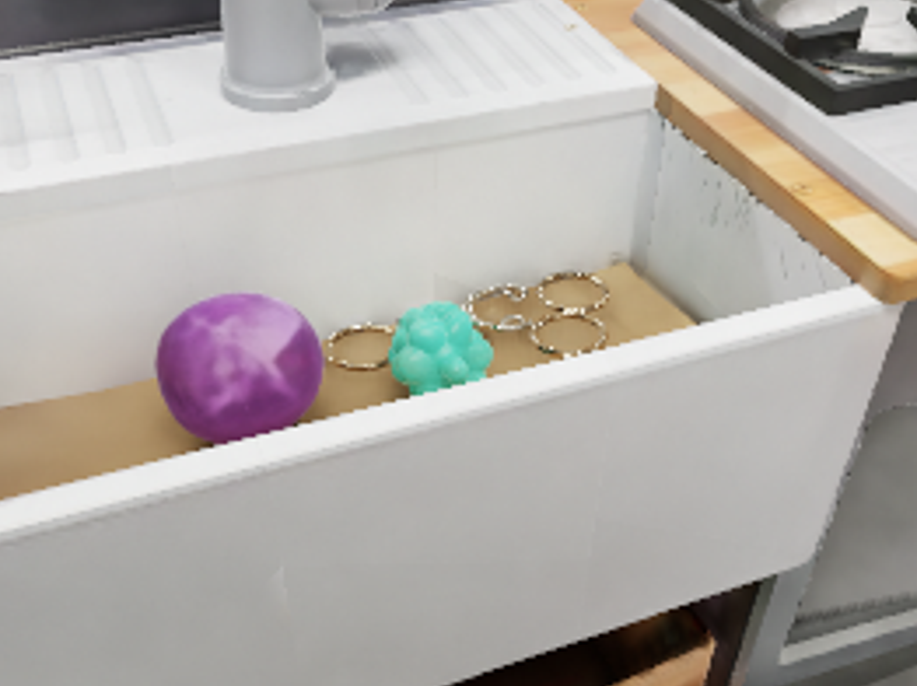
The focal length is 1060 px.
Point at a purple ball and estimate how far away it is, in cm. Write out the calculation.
Position in the image: (204, 365)
Edge pixels: (157, 386), (321, 343)
Size in pixels = √((321 − 157)² + (386 − 343)²) = 170 px
Actual size ≈ 6.6 cm
Depth = focal length × actual size ÷ size in pixels = 1060 × 6.6 ÷ 170 = 41.2 cm
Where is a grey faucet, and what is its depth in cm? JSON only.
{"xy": [267, 43], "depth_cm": 42.9}
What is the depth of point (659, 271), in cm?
51.5
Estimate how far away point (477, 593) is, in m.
0.39
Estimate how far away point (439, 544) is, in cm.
36.6
